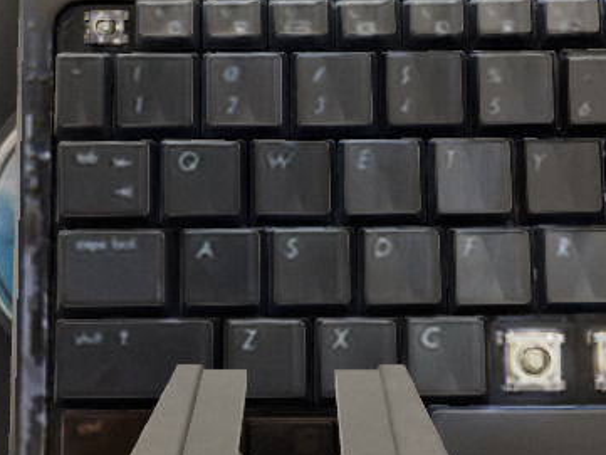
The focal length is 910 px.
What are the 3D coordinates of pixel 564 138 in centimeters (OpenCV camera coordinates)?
(5.4, -1.8, 18.7)

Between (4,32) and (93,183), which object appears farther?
(4,32)

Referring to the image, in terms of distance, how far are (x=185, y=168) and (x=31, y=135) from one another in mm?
33

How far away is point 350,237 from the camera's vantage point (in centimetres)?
18.4

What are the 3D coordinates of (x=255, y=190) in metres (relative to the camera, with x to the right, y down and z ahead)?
(-0.010, -0.007, 0.185)

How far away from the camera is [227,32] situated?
0.187m

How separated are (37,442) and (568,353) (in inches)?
4.29

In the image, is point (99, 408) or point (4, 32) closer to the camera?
point (99, 408)

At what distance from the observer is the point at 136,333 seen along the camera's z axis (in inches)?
7.16

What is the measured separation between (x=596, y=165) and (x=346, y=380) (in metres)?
0.072

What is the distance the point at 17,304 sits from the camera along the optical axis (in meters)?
0.184

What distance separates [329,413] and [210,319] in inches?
1.22

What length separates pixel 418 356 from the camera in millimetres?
181

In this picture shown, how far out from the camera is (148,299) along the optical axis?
0.599ft

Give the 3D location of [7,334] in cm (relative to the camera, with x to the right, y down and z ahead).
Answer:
(-6.8, 2.5, 20.8)

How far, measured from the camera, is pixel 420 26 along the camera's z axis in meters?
0.187

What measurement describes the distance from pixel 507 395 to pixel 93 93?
0.344 feet

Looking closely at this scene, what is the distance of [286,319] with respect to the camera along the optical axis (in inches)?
7.19

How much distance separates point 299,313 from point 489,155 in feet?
0.165

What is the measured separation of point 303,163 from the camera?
186 millimetres
